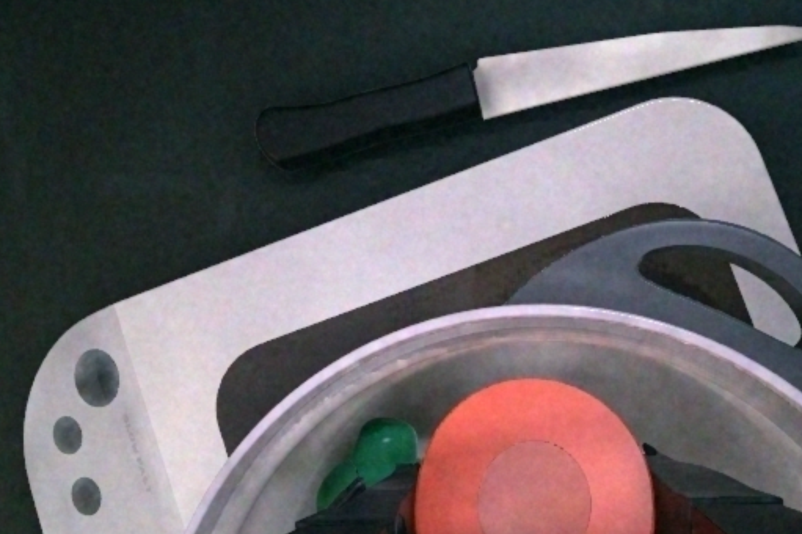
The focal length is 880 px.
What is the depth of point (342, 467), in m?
0.164
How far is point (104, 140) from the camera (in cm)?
23.4
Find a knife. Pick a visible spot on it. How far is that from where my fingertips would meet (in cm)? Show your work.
Where the fingertips would meet: at (528, 475), depth ≈ 14.6 cm
Knife: at (517, 87), depth ≈ 21.4 cm
Ahead = object depth − fingertip depth = 21.4 − 14.6 = 6.8 cm
Right of the fingertips ≈ 0.3 cm
Down from the fingertips ≈ -8.0 cm
Straight-line distance = √(ahead² + right² + down²) = √(6.8² + 0.3² + (-8.0)²) = 10.5 cm
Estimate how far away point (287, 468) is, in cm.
14.6
